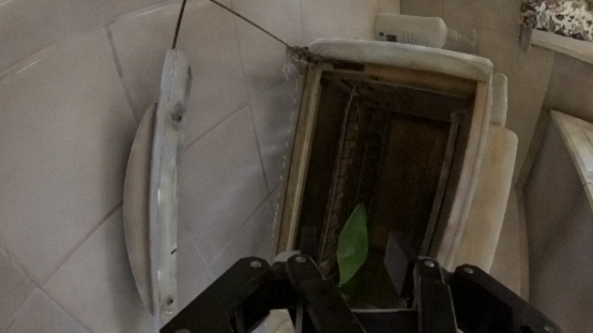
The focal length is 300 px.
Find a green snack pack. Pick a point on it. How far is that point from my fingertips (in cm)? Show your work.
Where the fingertips would meet: at (350, 243), depth ≈ 17.2 cm
Green snack pack: at (350, 242), depth ≈ 34.6 cm
Forward = object depth - fingertip depth = 34.6 - 17.2 = 17.4 cm
Right of the fingertips ≈ 2.3 cm
Down from the fingertips ≈ 2.3 cm
Distance = √(forward² + right² + down²) = √(17.4² + 2.3² + 2.3²) = 17.7 cm
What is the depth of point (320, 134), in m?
0.322
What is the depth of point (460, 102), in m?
0.253
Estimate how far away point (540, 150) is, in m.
0.714
